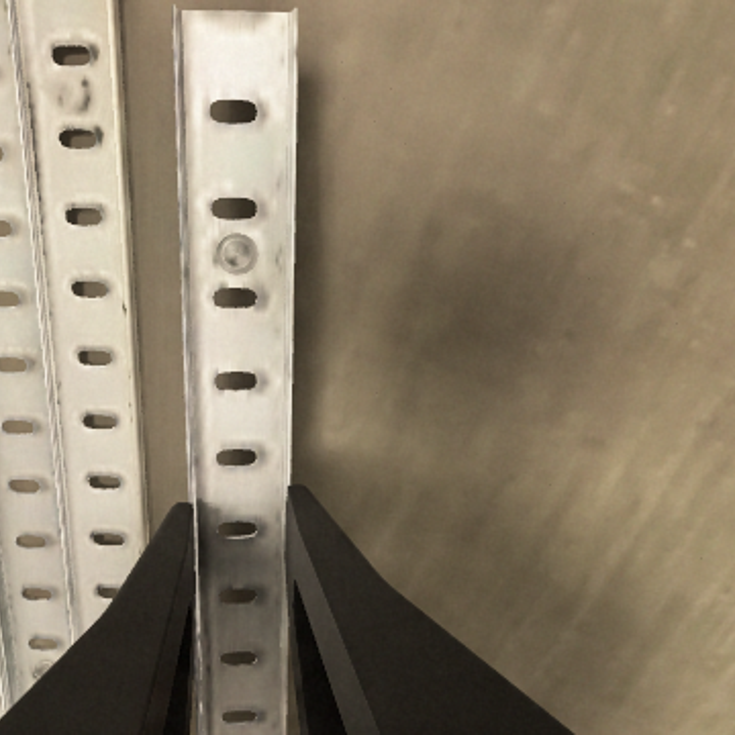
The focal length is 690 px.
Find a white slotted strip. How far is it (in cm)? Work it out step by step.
Pixel: (254, 168)
Opposite edges: (183, 369), (291, 369)
Size in pixels = 291 - 183 = 108 px
Actual size ≈ 1.6 cm
Depth = focal length · actual size / size in pixels = 690 · 1.6 / 108 = 10.2 cm
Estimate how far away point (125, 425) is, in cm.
13.2
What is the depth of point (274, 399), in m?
0.108
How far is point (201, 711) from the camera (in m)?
0.125
